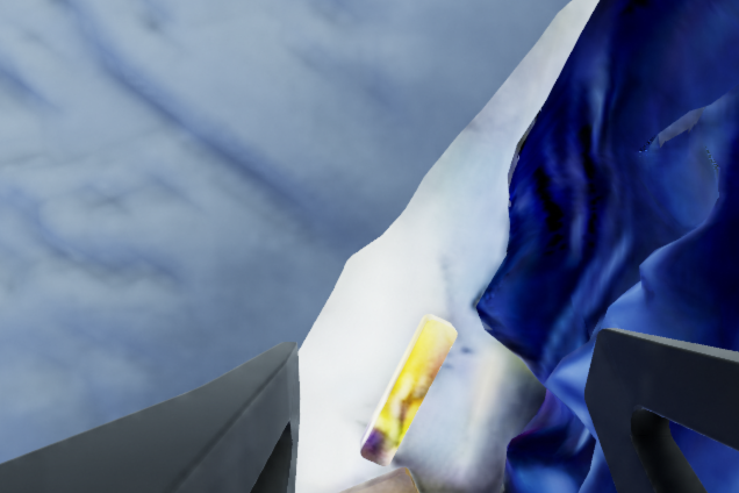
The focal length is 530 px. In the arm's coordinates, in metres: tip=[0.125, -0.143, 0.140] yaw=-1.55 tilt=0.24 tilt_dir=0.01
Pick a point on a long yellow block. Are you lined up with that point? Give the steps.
Long yellow block: pixel (392, 408)
Where the gripper would land: (378, 247)
Gap right in the image: about 0.007 m
Gap up in the image: about -0.084 m
Image right, in the arm's axes = (cos(yaw), sin(yaw)) = (cos(-1.55), sin(-1.55)) = (0.021, -1.000)
Image up, in the arm's axes = (-sin(yaw), cos(yaw)) = (1.000, 0.021)
Move = gap right * image right + gap up * image up = 0.007 * (0.021, -1.000) + (-0.084) * (1.000, 0.021) = (-0.084, -0.009) m
Goal = tip + move = (0.125, -0.143) + (-0.084, -0.009) = (0.041, -0.152) m
Length of the move = sqrt((-0.084)^2 + (-0.009)^2) = 0.084 m
Lined up (within 0.02 m)? 0.084 >= 0.02, so no
